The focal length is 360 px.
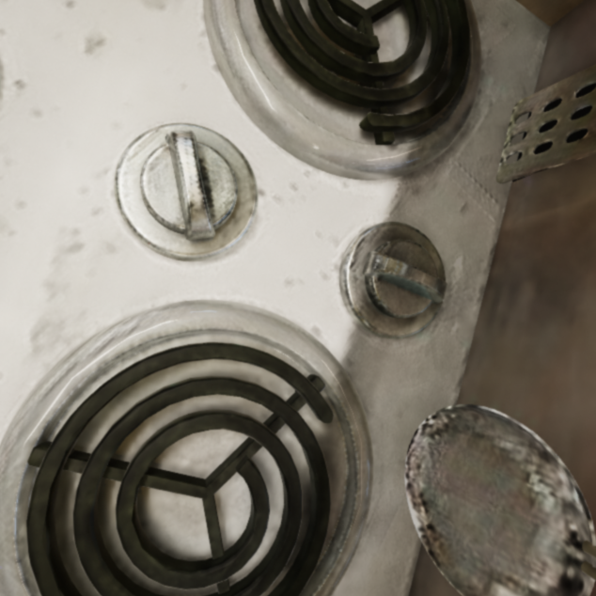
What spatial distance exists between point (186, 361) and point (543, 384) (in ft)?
0.439

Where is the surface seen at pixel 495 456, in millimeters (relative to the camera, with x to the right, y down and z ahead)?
(45, 36, 83)

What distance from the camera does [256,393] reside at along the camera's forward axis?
12.8cm

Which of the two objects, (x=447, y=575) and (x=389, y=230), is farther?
(x=389, y=230)

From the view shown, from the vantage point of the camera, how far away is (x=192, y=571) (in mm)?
119

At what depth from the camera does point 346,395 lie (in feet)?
0.474

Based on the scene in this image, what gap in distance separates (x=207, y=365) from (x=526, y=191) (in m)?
0.175

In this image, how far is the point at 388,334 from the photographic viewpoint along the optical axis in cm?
16.0

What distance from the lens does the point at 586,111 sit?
16.6 centimetres

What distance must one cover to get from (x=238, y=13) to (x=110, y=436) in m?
0.160

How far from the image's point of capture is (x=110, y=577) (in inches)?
4.38

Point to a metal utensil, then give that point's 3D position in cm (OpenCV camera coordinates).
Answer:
(509, 509), at (4.6, 4.6, 7.9)

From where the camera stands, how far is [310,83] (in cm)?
14.7

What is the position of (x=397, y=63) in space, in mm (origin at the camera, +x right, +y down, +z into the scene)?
(42, -100, 154)

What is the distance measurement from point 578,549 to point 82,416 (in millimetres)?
126

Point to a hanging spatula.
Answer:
(522, 168)

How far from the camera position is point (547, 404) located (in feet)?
0.446

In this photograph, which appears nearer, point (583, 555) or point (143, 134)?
point (583, 555)

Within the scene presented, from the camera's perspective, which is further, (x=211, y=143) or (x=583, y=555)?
(x=211, y=143)

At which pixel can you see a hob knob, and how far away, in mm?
(178, 183), 128 mm
